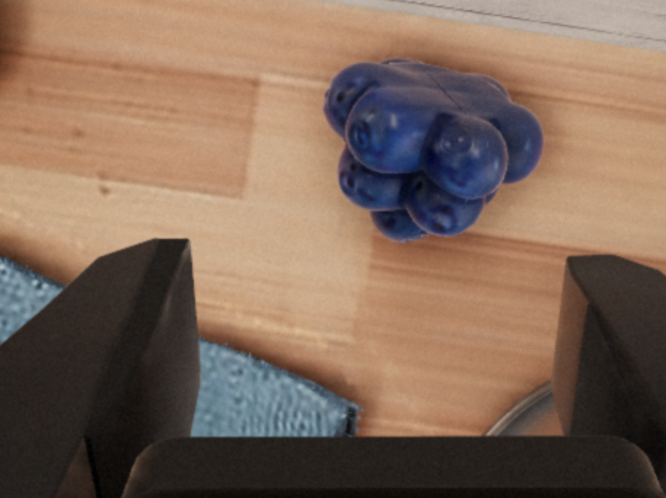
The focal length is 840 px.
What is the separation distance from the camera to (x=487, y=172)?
15.7 centimetres

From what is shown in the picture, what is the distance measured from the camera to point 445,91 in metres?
0.172

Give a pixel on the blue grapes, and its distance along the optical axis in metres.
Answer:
(439, 163), 0.159 metres

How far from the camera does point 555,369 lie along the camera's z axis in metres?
0.114

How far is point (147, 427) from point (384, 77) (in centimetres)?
10.0

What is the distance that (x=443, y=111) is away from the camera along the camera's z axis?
0.530ft

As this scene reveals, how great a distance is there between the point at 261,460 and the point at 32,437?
0.132 feet

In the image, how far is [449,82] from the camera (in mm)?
176

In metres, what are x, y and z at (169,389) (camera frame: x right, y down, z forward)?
(-0.018, 0.016, 0.099)

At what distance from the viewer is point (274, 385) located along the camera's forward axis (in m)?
0.198

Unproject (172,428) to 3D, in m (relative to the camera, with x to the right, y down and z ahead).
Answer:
(-0.018, 0.021, 0.100)

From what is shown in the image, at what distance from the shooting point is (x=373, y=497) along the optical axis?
0.041 m

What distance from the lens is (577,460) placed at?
4.2 cm

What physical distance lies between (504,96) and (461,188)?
0.029 meters

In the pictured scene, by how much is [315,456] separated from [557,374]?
3.01 inches
